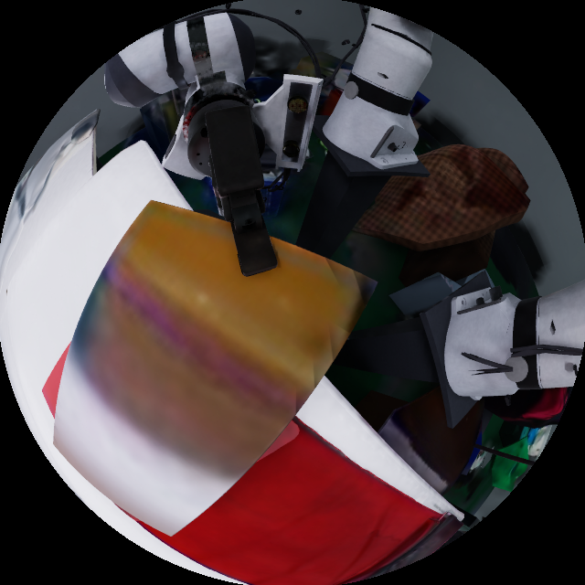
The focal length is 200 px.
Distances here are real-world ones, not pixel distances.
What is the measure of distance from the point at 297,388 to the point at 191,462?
0.092 meters

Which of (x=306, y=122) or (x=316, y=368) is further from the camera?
(x=306, y=122)

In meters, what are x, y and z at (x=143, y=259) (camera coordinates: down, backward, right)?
(-0.023, -0.112, -0.101)

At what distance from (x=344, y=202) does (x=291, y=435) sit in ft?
1.552

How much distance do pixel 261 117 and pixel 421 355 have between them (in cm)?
45.1

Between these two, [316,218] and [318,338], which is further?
[316,218]

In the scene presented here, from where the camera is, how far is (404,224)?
0.652 m

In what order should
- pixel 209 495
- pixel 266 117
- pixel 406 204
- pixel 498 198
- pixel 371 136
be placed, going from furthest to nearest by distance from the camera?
pixel 406 204, pixel 498 198, pixel 371 136, pixel 266 117, pixel 209 495

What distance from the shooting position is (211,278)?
11.6 centimetres

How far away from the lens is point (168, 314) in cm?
10.8

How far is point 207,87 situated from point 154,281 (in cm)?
21.3

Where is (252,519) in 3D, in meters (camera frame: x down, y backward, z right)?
(0.278, -0.134, -0.049)

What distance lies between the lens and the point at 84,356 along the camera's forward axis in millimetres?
91

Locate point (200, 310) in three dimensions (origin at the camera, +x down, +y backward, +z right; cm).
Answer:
(1.0, -11.2, -5.4)

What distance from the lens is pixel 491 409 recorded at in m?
0.523

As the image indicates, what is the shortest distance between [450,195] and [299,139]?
0.641m

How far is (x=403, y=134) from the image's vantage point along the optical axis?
24.9 cm

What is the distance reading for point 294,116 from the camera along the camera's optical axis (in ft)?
0.523

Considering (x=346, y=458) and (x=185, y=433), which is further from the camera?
(x=346, y=458)

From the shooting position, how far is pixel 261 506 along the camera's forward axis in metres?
0.142

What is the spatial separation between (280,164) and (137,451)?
1.093ft

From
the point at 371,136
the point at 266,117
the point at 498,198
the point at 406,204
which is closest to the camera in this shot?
the point at 266,117

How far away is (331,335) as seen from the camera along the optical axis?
119mm
